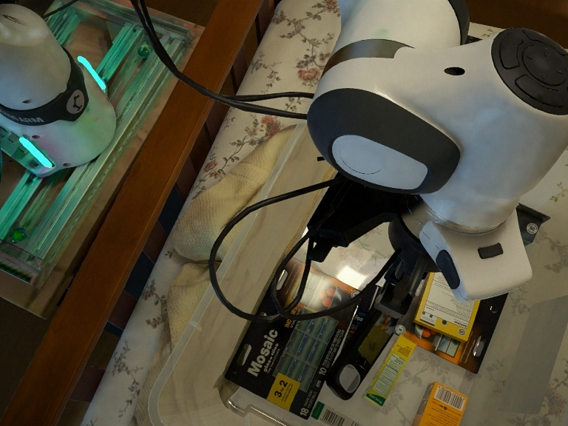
Q1. camera to the surface at 202,30 longer than camera to the slim yellow green box at 372,393?
A1. Yes

Q2. So how far away from us is the surface at 163,271 in this picture? Say it as you would aloud.
A2. Eight hundred ninety-six millimetres

Q3. How far is the surface at 109,243 beyond the surface at 408,29 as seen from the camera? Say it as you would aloud.
A3. Three hundred eighty millimetres

